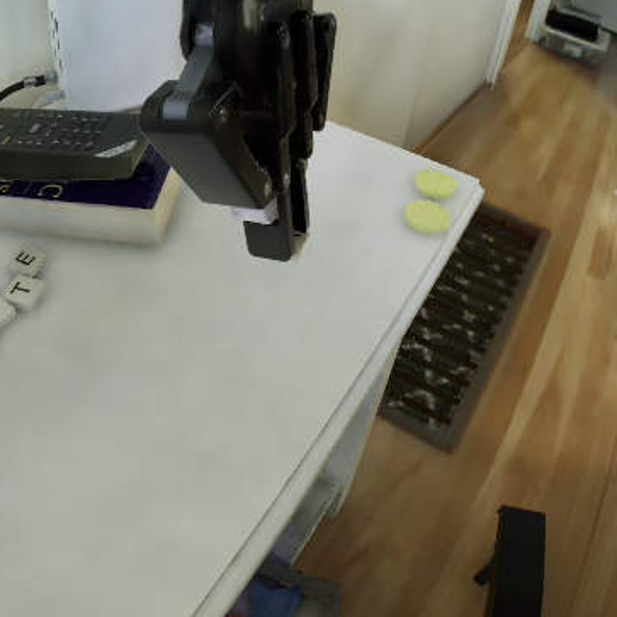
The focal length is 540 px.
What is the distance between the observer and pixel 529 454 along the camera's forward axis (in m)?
0.924

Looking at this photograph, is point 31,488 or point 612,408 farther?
point 612,408

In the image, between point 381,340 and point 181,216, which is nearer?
point 381,340

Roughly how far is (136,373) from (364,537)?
67.0 centimetres

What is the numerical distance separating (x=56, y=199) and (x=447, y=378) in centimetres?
90.4

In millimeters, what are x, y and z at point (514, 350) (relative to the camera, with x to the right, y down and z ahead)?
(437, 100, 1095)

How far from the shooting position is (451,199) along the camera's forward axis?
1.231 feet

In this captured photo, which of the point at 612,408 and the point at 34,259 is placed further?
the point at 612,408

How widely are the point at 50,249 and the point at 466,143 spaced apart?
1.641 meters

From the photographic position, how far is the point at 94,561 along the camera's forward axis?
0.188 meters

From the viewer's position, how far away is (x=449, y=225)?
354 mm

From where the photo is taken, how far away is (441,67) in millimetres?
1443

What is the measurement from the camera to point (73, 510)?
20.1 cm

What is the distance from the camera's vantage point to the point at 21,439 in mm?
218

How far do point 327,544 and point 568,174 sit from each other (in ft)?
4.780

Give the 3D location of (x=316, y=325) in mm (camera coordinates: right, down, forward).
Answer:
(4, 9, 284)

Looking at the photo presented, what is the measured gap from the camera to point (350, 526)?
820mm
